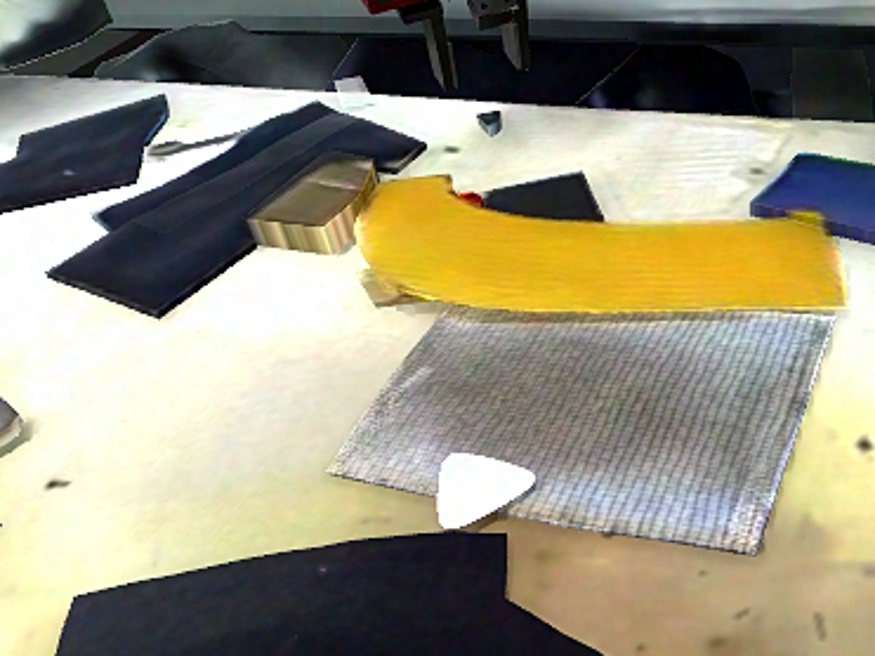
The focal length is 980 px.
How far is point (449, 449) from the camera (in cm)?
47.7
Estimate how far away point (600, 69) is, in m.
1.492
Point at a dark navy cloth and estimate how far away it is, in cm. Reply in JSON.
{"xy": [149, 248], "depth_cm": 65.8}
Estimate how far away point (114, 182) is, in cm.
75.0
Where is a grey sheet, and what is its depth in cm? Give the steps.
Pixel: (479, 378)
Edge pixels: (391, 375), (794, 437)
Size in pixels = √((794 − 391)² + (437 − 375)²) = 408 px
Actual size ≈ 21.4 cm
Depth = focal length × actual size / size in pixels = 980 × 21.4 / 408 = 51.4 cm
